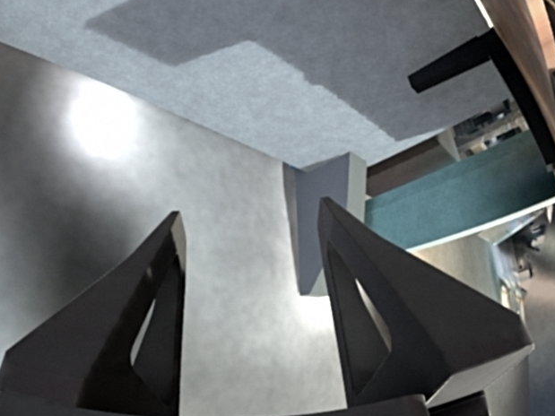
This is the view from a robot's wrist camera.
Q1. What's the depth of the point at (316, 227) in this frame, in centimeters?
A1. 124.0cm

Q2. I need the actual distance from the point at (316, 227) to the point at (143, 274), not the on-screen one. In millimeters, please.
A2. 1181mm

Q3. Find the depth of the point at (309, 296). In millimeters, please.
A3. 1226mm

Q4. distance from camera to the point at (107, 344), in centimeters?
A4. 5.1cm

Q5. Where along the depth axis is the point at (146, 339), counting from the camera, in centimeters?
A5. 9.4cm

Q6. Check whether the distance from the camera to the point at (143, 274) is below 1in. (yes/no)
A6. no

